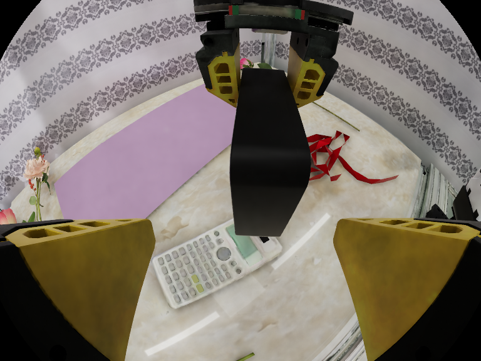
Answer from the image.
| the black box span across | 1.6 inches |
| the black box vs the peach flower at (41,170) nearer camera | The black box |
